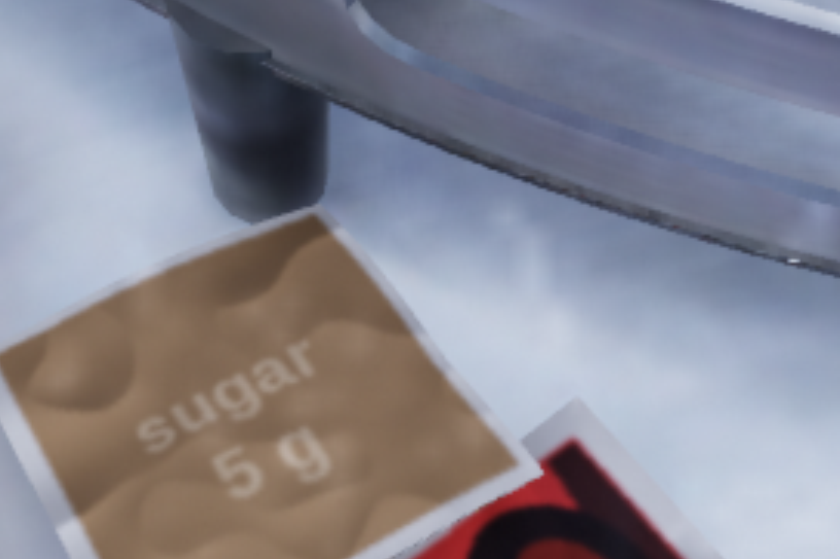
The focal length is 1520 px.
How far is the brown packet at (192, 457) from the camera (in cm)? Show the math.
True span ≈ 4.5 cm
Edge pixels: (55, 529), (428, 336)
Apparent span = √((428 - 55)² + (529 - 336)²) = 420 px
Distance from the camera = focal length × true span / apparent span = 1520 × 4.5 / 420 = 16.3 cm
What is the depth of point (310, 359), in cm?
16.2
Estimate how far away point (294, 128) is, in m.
0.15
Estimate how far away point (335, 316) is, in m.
0.16
